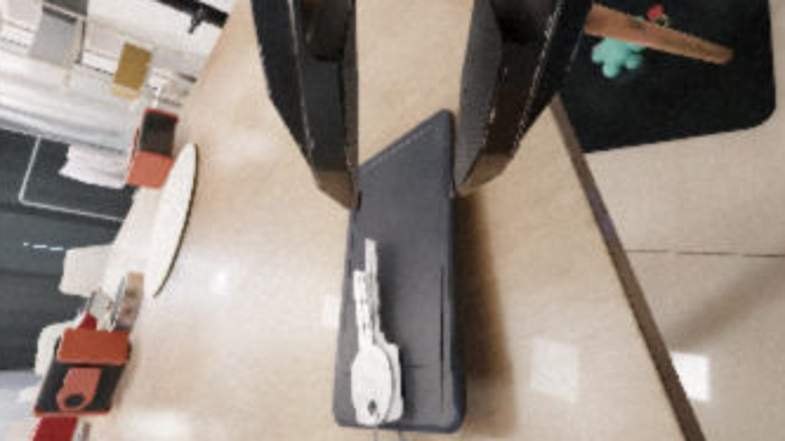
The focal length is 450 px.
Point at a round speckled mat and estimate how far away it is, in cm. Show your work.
Pixel: (163, 274)
Edge pixels: (153, 296), (191, 144)
Apparent size = √((191 − 153)² + (296 − 144)²) = 157 px
Physical size ≈ 19.2 cm
Distance from the camera = focal length × physical size ÷ apparent size = 450 × 19.2 ÷ 157 = 55.0 cm
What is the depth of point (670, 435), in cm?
9.3
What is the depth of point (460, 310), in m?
0.135
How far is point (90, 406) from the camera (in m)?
0.572
